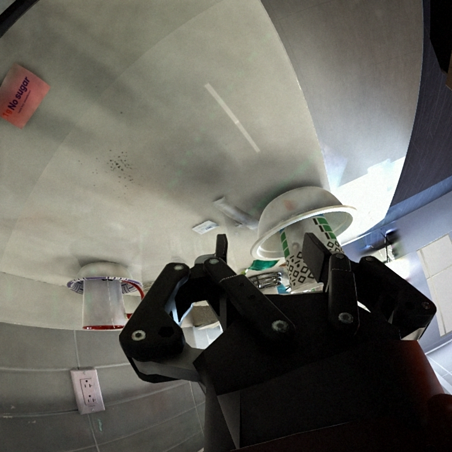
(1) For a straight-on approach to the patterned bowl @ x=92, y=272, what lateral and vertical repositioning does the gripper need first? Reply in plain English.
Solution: 10.0 inches to the left and 4.7 inches down to line up with the patterned bowl @ x=92, y=272.
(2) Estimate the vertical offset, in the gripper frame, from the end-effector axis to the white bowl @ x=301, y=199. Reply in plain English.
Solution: For the arm to point straight at the white bowl @ x=301, y=199, its up/down shift in the gripper's frame is 0.4 inches up.
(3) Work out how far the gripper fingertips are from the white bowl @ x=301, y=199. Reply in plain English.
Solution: 4.2 inches in a straight line.
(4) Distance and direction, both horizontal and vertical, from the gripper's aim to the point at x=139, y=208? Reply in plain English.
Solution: Slide 5.0 inches to the left and 0.1 inches up.
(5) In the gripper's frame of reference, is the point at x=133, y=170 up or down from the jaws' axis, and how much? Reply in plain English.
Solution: The up/down move of the end effector in its own frame that lines it up with the point at x=133, y=170 is 2.0 inches up.
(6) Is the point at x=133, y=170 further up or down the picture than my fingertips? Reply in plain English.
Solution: In the picture, the point at x=133, y=170 appears further up.
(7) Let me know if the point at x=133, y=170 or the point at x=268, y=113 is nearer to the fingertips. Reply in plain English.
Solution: the point at x=268, y=113
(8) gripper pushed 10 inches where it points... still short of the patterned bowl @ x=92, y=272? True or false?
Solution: false
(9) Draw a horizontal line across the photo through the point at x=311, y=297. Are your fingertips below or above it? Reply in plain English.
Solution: In the photo, the fingertips are above the point at x=311, y=297.
